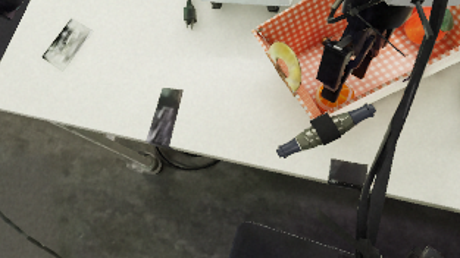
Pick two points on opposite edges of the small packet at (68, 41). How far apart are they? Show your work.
True size ≈ 12.0 cm
Edge pixels: (51, 64), (82, 24)
Size in pixels = √((82 - 51)² + (64 - 24)²) = 51 px
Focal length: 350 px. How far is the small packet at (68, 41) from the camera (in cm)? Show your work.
Depth = focal length · true size / size in pixels = 350 · 12.0 / 51 = 82.4 cm
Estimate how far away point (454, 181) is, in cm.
45.6
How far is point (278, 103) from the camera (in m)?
0.59
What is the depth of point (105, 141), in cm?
117.0
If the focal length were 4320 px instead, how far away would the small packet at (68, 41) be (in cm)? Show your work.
Depth = focal length · true size / size in pixels = 4320 · 12.0 / 51 = 1016.5 cm
